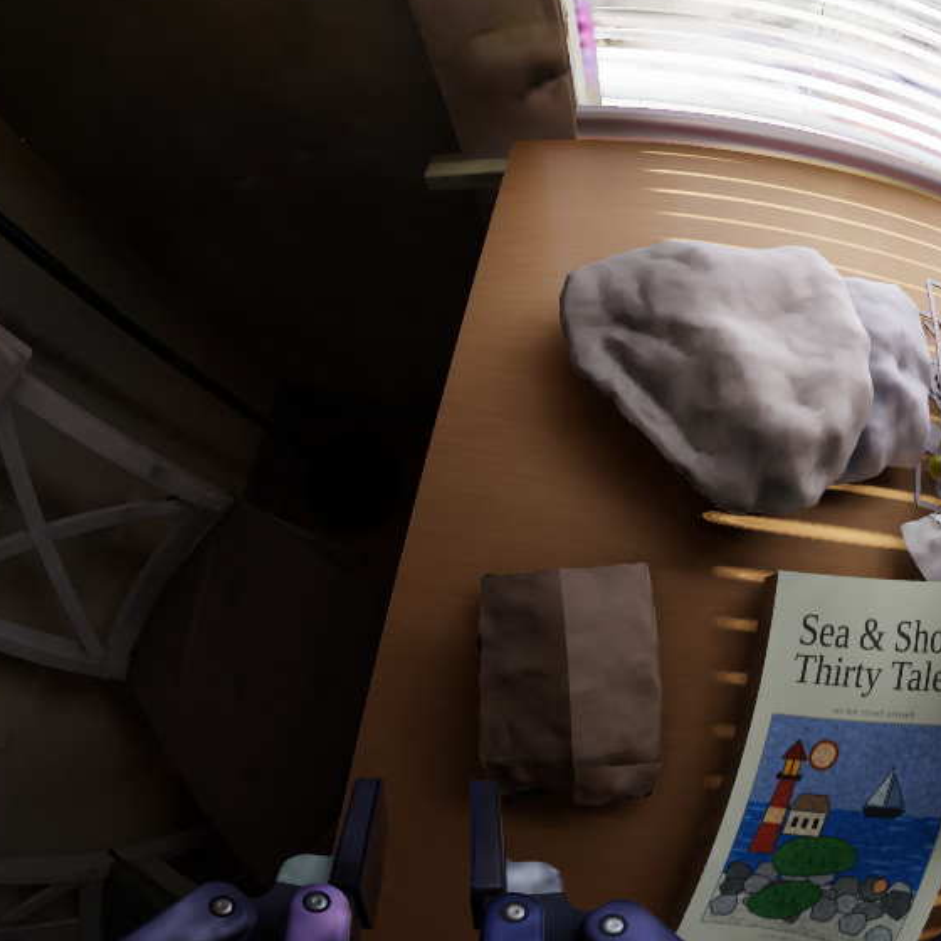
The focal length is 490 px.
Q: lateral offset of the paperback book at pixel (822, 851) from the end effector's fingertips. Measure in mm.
right by 176 mm
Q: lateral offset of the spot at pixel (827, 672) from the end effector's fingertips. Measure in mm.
right by 177 mm
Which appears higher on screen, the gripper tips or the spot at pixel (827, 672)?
the spot at pixel (827, 672)
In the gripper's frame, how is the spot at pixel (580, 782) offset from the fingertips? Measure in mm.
right by 60 mm, down by 55 mm, forward by 59 mm
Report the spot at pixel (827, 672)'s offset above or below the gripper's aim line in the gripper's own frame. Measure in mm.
down by 13 mm
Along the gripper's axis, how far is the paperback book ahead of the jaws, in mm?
around 8 mm
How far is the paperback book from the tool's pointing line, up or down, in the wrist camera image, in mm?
down by 91 mm
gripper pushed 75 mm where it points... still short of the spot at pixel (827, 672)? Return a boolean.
false
